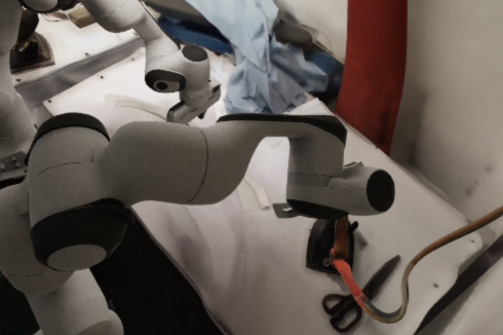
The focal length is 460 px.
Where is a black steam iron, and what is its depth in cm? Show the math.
Position in the image: (324, 234)
Edge pixels: (306, 264), (354, 258)
Apparent size = √((354 − 306)² + (264 − 258)²) = 48 px
Actual size ≈ 13.5 cm
Distance = focal length × actual size / apparent size = 460 × 13.5 / 48 = 129.4 cm
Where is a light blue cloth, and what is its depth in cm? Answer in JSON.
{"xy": [250, 27], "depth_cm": 159.2}
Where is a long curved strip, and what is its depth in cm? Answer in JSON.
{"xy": [108, 99], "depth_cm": 158.8}
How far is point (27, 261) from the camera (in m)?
0.63
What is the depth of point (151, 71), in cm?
123.1
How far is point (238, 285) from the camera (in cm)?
122.0
